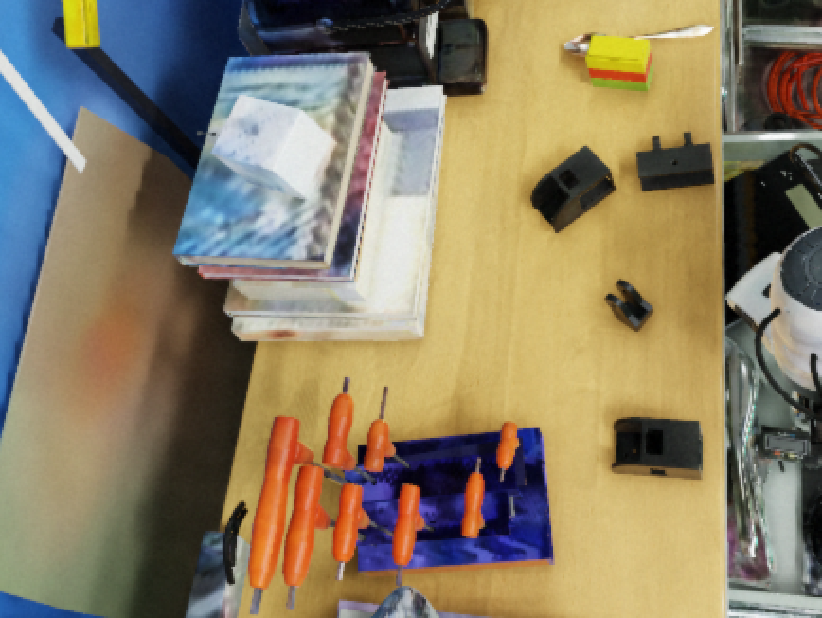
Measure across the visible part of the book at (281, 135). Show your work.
True size ≈ 24.2 cm
Edges: (250, 267), (301, 54)
Size in pixels = √((301 - 250)² + (267 - 54)²) = 219 px
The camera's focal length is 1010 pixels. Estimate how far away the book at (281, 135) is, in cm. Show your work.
Distance from the camera = focal length · true size / size in pixels = 1010 · 24.2 / 219 = 111.6 cm
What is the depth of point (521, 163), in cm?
115.8
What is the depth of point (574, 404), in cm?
101.1
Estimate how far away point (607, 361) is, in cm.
102.2
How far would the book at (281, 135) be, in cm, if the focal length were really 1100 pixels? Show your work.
Distance from the camera = focal length · true size / size in pixels = 1100 · 24.2 / 219 = 121.6 cm
